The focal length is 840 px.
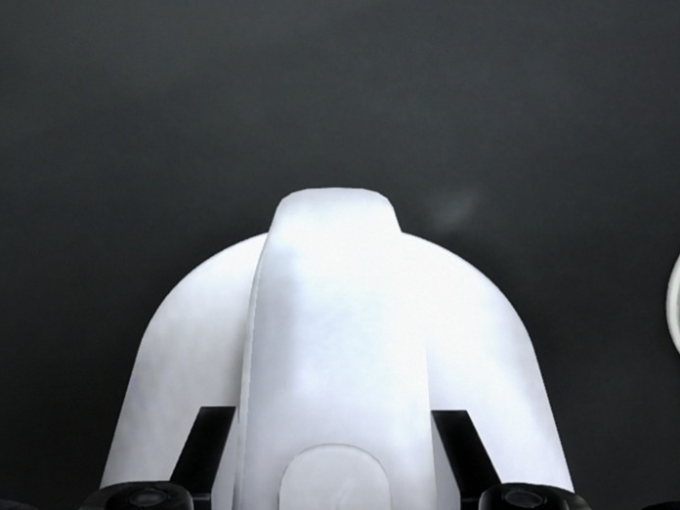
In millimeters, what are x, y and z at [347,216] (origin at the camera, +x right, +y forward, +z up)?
(2, 178, 8)

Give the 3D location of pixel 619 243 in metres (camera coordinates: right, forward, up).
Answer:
(0.085, 0.258, 0.003)

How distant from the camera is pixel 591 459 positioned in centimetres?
29.9

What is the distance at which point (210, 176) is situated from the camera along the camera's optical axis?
0.247m

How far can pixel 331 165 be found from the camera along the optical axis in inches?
9.65

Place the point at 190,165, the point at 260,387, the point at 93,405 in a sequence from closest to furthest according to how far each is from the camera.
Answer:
the point at 260,387 → the point at 190,165 → the point at 93,405

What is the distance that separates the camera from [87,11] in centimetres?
22.4

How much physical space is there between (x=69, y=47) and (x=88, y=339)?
0.096 m

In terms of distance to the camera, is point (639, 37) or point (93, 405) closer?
point (639, 37)

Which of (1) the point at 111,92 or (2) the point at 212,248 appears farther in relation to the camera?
(2) the point at 212,248

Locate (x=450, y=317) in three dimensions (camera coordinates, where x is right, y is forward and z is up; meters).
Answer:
(0.028, 0.216, -0.016)

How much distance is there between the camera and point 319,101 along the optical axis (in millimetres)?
236

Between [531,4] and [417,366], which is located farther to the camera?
[531,4]

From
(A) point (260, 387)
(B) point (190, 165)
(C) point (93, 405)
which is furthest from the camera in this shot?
(C) point (93, 405)

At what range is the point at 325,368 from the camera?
0.128 m

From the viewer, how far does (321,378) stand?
127 millimetres

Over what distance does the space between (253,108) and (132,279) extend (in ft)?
0.226

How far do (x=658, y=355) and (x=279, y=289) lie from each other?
177 millimetres

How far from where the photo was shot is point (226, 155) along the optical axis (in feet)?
0.799

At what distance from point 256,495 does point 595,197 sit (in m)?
0.167

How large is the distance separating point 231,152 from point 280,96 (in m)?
0.023

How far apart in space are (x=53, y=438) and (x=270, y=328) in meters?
0.188

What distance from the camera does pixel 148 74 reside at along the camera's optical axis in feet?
0.761
